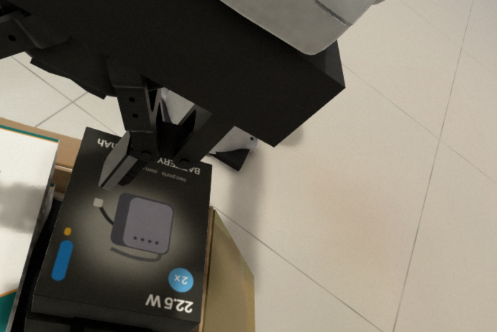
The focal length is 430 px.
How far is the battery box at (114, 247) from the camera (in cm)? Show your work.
Actual size ≈ 9.8 cm
Edges: (53, 229), (204, 275)
Apparent size = √((204 − 53)² + (275 − 229)²) = 158 px
Distance = focal length × actual size ÷ apparent size = 430 × 9.8 ÷ 158 = 26.7 cm
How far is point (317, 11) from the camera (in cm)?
7.3
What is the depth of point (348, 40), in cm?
113.2
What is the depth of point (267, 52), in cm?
9.1
